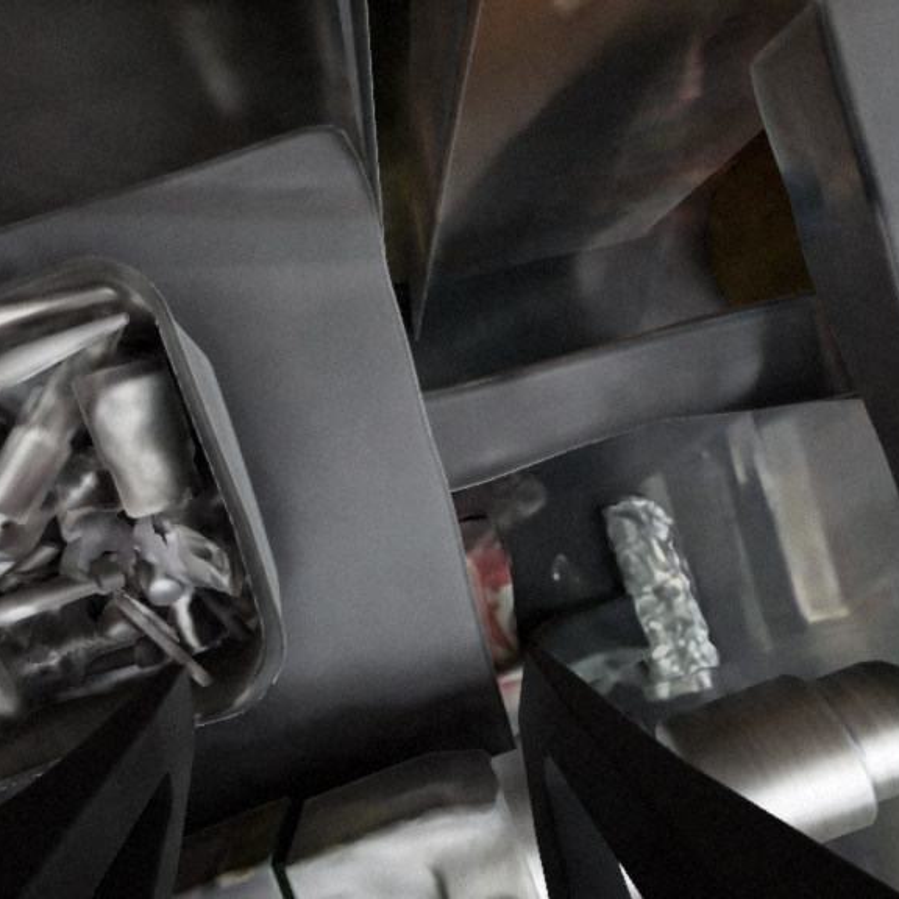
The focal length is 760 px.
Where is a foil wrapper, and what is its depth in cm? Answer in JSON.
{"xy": [642, 547], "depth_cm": 70.8}
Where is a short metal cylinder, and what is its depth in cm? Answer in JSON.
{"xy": [150, 434], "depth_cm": 17.9}
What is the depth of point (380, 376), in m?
0.221
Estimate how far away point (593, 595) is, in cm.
71.7
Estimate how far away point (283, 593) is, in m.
0.224
